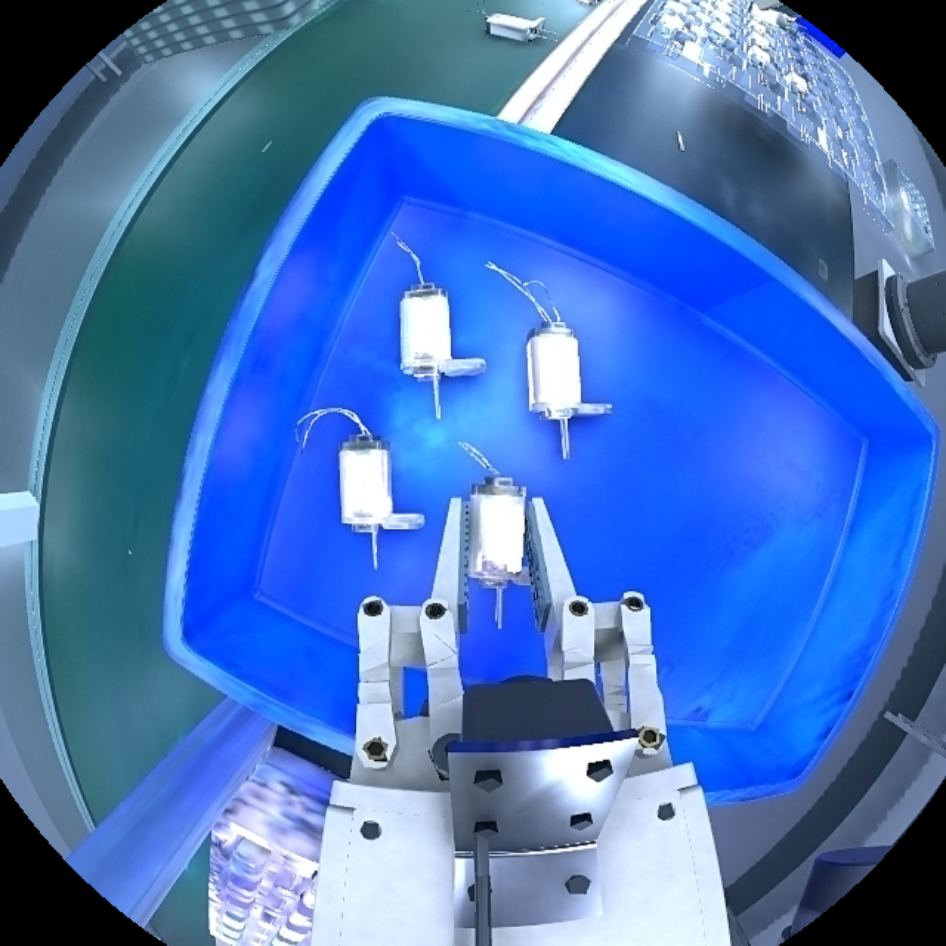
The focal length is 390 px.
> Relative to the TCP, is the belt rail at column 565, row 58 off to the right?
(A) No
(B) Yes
B
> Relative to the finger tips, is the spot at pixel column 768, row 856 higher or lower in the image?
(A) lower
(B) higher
A
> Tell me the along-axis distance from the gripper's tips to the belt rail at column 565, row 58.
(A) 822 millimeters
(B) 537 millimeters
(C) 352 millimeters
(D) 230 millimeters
D
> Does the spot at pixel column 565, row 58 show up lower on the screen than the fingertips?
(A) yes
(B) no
B
